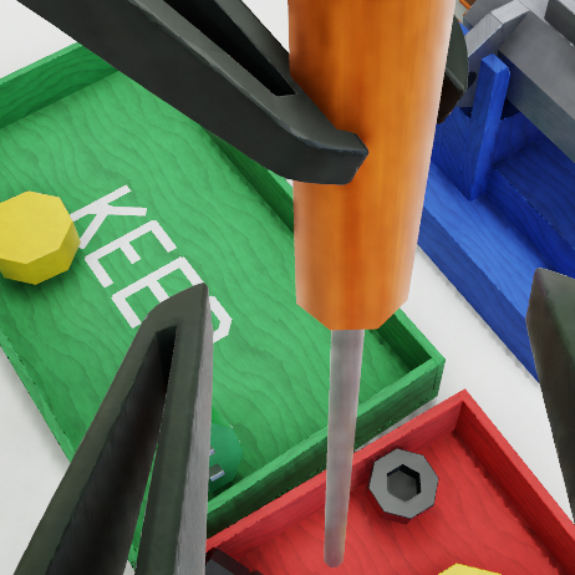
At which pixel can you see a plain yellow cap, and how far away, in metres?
[40, 222], 0.424 metres

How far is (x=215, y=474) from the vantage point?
1.155 ft

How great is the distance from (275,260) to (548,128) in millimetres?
138

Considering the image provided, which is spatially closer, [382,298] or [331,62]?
[331,62]

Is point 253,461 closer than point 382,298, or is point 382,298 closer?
point 382,298

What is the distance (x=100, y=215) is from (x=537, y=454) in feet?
0.748

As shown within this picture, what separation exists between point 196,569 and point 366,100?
5.7cm

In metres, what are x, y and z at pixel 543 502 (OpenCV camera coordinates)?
(0.093, 0.078, 0.343)

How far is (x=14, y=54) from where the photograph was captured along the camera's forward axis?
527 millimetres

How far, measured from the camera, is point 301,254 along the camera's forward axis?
14.8 centimetres

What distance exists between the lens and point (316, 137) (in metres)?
0.117

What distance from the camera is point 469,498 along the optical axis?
14.66 inches

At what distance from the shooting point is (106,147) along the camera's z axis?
1.573ft

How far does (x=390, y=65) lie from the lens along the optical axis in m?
0.109

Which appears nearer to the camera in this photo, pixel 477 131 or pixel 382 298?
pixel 382 298

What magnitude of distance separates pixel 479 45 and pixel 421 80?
25.5 cm

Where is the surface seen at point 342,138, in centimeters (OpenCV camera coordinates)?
(0.7, -1.8, 11.8)

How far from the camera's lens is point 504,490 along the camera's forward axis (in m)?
0.372
